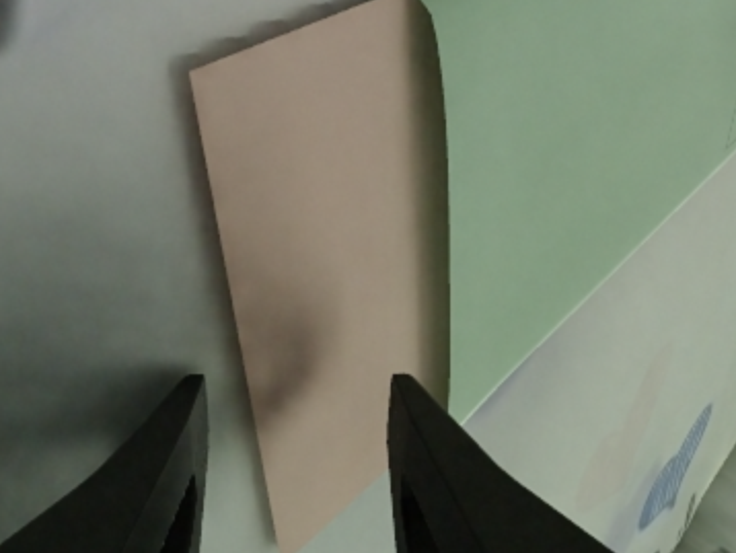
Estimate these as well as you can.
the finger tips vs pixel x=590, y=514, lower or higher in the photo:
higher
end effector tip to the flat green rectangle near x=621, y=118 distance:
106 millimeters
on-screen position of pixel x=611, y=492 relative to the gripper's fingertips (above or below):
below
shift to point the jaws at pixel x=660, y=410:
right by 171 millimeters and down by 162 millimeters
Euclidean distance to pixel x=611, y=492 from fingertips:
276 millimeters
